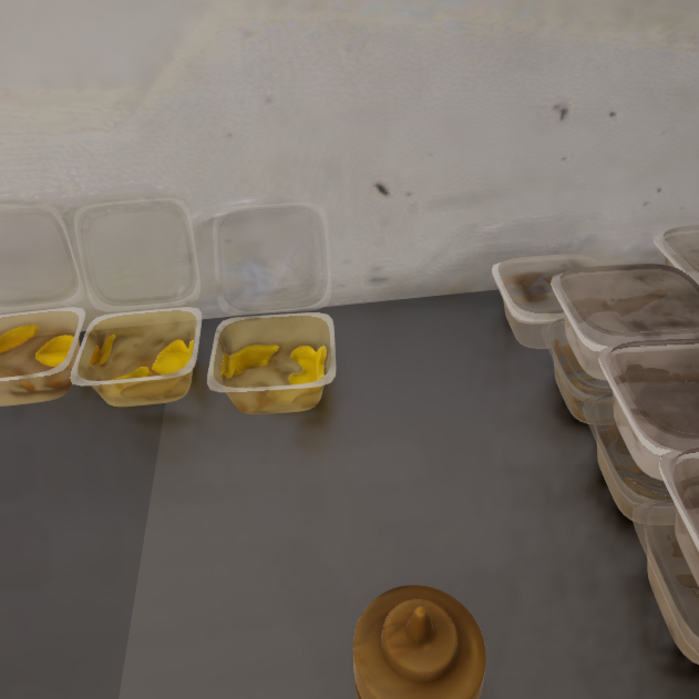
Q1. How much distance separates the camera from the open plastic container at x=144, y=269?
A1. I'd say 67.5cm.

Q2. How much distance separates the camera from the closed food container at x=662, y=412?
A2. I'd say 44.6cm.

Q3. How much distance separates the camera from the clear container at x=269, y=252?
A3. I'd say 67.2cm.

